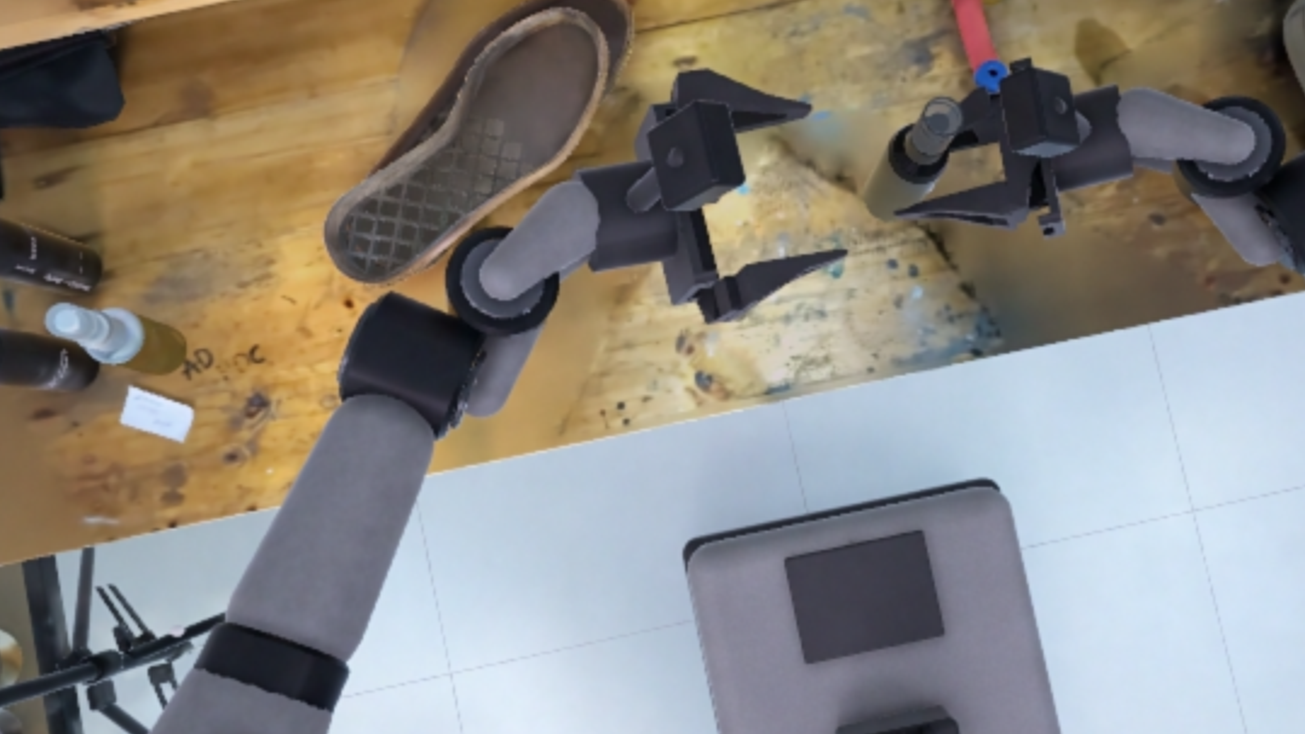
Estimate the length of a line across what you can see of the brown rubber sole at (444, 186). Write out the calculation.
True span ≈ 25.8 cm
Edge pixels: (354, 280), (597, 29)
Span in pixels = √((597 − 354)² + (280 − 29)²) = 349 px
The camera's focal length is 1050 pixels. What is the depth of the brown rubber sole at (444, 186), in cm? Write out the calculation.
Depth = focal length × true span ÷ span in pixels = 1050 × 25.8 ÷ 349 = 77.6 cm
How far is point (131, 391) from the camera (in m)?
0.786
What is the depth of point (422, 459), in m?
0.518
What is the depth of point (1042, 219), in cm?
62.5
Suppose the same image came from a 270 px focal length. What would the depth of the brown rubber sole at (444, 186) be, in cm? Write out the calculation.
Depth = focal length × true span ÷ span in pixels = 270 × 25.8 ÷ 349 = 20.0 cm
